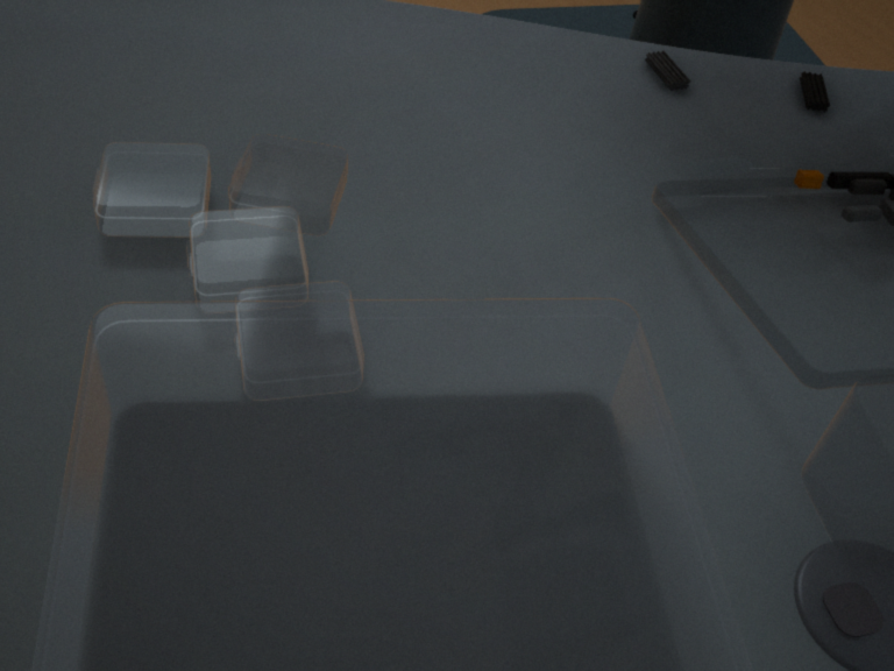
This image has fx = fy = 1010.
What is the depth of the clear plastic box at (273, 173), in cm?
51.9
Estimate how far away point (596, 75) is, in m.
0.649
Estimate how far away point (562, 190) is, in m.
0.566
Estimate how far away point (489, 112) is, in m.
0.609
